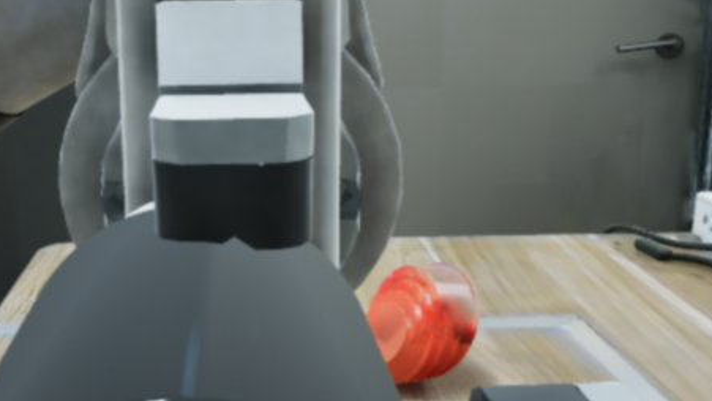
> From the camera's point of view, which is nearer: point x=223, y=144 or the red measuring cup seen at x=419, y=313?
point x=223, y=144
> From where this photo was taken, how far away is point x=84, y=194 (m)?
0.207
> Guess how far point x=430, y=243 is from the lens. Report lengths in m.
0.878
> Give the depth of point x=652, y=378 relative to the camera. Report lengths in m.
0.615
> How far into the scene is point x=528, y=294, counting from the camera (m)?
0.754
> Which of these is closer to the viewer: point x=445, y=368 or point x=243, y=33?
point x=243, y=33
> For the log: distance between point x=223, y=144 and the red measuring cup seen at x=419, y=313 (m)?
0.489
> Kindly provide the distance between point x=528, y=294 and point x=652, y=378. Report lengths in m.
0.154
